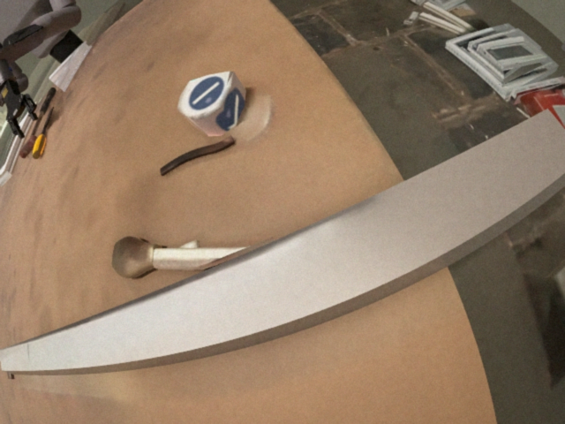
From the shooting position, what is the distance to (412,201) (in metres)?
0.13

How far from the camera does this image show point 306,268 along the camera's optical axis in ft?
0.45

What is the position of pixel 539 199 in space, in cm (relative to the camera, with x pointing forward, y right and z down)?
(11.1, 16.6, -0.8)

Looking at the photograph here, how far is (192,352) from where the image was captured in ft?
0.48

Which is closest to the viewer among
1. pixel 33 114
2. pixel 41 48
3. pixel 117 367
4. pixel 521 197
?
pixel 521 197

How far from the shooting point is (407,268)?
0.12 m

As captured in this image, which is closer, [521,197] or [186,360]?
[521,197]

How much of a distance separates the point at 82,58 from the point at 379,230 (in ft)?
3.19

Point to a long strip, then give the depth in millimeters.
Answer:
(408,215), 129 millimeters

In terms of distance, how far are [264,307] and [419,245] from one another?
3.51 inches

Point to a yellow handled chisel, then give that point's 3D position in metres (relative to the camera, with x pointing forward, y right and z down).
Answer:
(42, 139), at (0.430, -0.582, -0.177)

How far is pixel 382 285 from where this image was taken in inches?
4.81

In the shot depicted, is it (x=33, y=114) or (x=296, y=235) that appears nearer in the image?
(x=296, y=235)

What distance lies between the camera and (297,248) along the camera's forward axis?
0.14m

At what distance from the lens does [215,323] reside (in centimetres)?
14.2

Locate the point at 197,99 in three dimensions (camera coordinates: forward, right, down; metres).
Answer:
(0.210, -0.076, -0.100)

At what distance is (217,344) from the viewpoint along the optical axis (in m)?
0.14

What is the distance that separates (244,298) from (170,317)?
5.8 cm

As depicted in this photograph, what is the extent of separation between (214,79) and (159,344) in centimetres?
22.0
